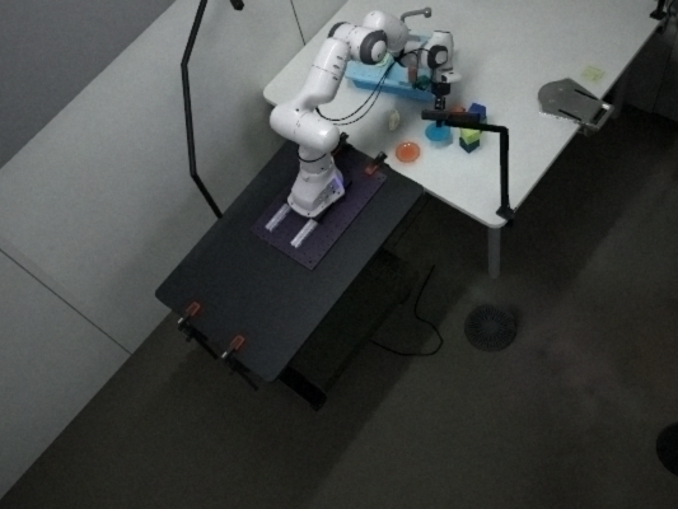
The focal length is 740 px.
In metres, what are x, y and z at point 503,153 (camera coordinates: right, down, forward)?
(0.524, -0.323, 2.386)

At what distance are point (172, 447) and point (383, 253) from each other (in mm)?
1250

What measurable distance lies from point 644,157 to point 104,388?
8.888 feet

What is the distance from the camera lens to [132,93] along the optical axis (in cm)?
262.1

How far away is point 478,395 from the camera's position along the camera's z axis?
10.102 ft

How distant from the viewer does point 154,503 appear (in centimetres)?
310.8

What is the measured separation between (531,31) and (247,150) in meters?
1.313

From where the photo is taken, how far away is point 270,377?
246.0 cm

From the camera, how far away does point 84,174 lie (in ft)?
8.658

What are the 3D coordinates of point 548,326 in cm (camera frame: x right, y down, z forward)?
(88.7, 30.4, 316.2)

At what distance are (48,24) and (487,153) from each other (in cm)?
160.4

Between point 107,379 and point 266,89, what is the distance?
4.981 ft

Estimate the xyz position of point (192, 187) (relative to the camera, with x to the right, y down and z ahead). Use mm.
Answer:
(-630, -288, 3167)

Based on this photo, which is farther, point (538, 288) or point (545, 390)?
point (538, 288)

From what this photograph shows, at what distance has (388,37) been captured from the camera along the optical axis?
2458 millimetres

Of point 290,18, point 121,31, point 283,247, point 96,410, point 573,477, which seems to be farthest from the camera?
point 96,410

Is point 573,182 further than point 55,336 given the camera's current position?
Yes

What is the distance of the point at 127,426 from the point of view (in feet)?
10.791

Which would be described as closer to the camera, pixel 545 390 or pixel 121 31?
pixel 121 31

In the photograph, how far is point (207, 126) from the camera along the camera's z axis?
3038 mm

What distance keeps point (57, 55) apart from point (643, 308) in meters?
2.454

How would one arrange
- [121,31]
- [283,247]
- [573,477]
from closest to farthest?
[121,31]
[283,247]
[573,477]

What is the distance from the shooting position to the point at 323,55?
2340mm
